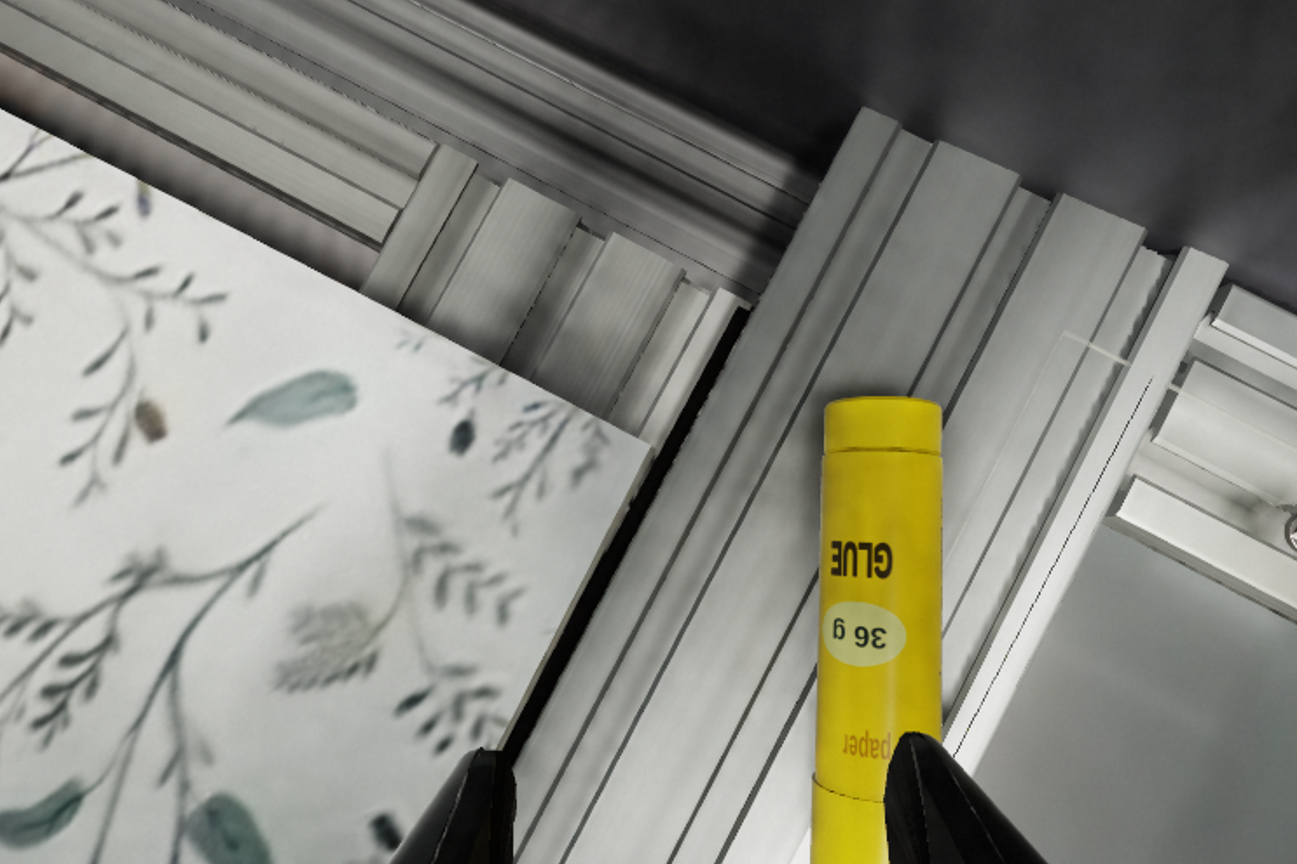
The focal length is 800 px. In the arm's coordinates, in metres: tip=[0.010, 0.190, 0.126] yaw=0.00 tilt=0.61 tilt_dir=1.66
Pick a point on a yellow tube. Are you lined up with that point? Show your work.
Yellow tube: pixel (861, 693)
Spot straight below the gripper: (710, 660)
Error right in the image ~ 0.029 m
Error up in the image ~ -0.002 m
Image right, in the arm's axes = (cos(yaw), sin(yaw)) = (cos(0.00), sin(0.00)) = (1.000, 0.000)
Image up, in the arm's axes = (-sin(yaw), cos(yaw)) = (0.000, 1.000)
Move = error right * image right + error up * image up = 0.029 * (1.000, 0.000) + (-0.002) * (0.000, 1.000) = (0.029, -0.002) m
Goal = tip + move = (0.010, 0.190) + (0.029, -0.002) = (0.039, 0.188) m
Distance to move = sqrt(0.029**2 + (-0.002)**2) = 0.029 m
Lined up (within 0.02 m)? 0.029 >= 0.02, so no
